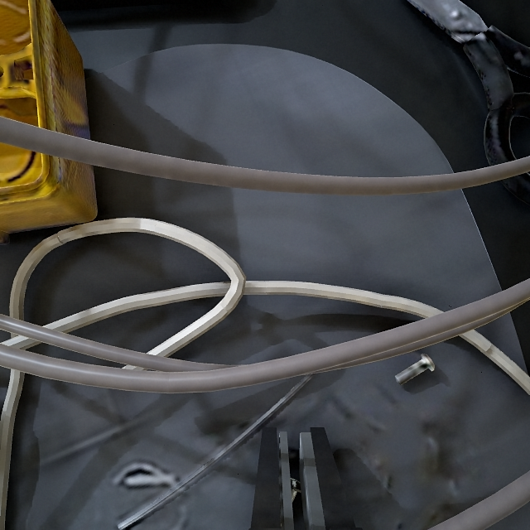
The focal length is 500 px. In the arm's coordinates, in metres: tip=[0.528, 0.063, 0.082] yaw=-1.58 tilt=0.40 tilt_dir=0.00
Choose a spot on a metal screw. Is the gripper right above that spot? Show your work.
Metal screw: pixel (400, 378)
Spot straight below the gripper: (292, 447)
Offset right in the image ~ 0.032 m
Offset up in the image ~ 0.020 m
Image right, in the arm's axes = (cos(yaw), sin(yaw)) = (cos(-1.58), sin(-1.58)) = (-0.009, -1.000)
Image up, in the arm's axes = (-sin(yaw), cos(yaw)) = (1.000, -0.009)
Move = offset right * image right + offset up * image up = 0.032 * (-0.009, -1.000) + 0.020 * (1.000, -0.009) = (0.020, -0.032) m
New position = tip + move = (0.528, 0.063) + (0.020, -0.032) = (0.548, 0.031) m
Length of the move = sqrt(0.020**2 + (-0.032)**2) = 0.038 m
Lined up (within 0.02 m)? 0.038 >= 0.02, so no
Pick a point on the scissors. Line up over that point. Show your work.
Scissors: pixel (490, 63)
Spot straight below the gripper: (292, 447)
Offset right in the image ~ 0.065 m
Offset up in the image ~ 0.120 m
Image right, in the arm's axes = (cos(yaw), sin(yaw)) = (cos(-1.58), sin(-1.58)) = (-0.009, -1.000)
Image up, in the arm's axes = (-sin(yaw), cos(yaw)) = (1.000, -0.009)
Move = offset right * image right + offset up * image up = 0.065 * (-0.009, -1.000) + 0.120 * (1.000, -0.009) = (0.119, -0.066) m
New position = tip + move = (0.528, 0.063) + (0.119, -0.066) = (0.647, -0.003) m
Length of the move = sqrt(0.119**2 + (-0.066)**2) = 0.136 m
Lined up to begin with (within 0.02 m)? 0.136 >= 0.02, so no
